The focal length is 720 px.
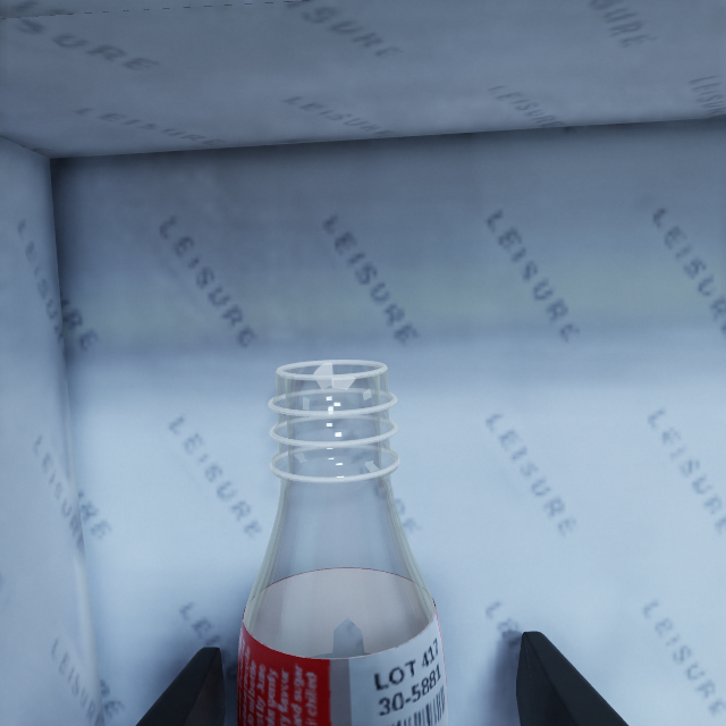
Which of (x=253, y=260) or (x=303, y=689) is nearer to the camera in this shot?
(x=303, y=689)

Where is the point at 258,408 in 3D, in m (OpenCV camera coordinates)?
(-0.018, 0.008, 0.123)

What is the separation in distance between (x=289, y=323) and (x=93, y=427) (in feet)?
0.128

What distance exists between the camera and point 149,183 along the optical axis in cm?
11.9

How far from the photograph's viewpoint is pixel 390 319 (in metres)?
0.121

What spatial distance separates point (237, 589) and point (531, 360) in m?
0.065

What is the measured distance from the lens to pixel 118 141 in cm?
11.0

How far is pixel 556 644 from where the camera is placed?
0.416ft

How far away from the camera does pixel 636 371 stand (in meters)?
0.121

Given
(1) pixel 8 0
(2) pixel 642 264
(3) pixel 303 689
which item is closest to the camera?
(1) pixel 8 0

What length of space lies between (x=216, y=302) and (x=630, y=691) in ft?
0.327

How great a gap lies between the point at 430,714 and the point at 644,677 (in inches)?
1.87

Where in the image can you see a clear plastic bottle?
(332, 590)

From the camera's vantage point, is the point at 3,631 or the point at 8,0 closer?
the point at 8,0

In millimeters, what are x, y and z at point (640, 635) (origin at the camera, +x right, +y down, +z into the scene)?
(49, 48, 126)

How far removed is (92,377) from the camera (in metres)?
0.124

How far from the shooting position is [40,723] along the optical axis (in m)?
0.111

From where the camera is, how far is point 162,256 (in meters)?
0.121
